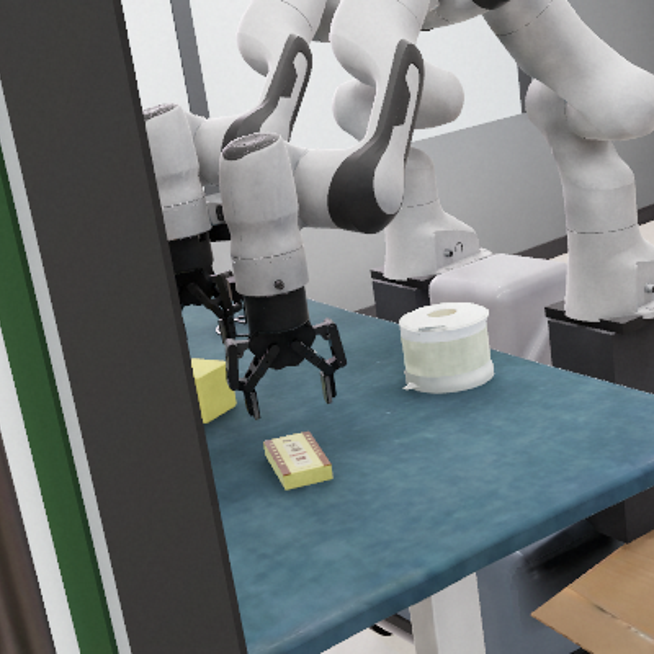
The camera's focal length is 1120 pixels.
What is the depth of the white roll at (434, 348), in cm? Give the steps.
Physical size: about 12.2 cm
Endpoints: (403, 350), (488, 345)
Apparent size = sqrt((488 - 403)^2 + (350 - 345)^2) = 85 px
Distance = focal length * physical size / apparent size = 1120 * 12.2 / 85 = 160.8 cm
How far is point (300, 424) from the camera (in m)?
1.553
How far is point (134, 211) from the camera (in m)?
0.566
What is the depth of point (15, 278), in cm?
60.1
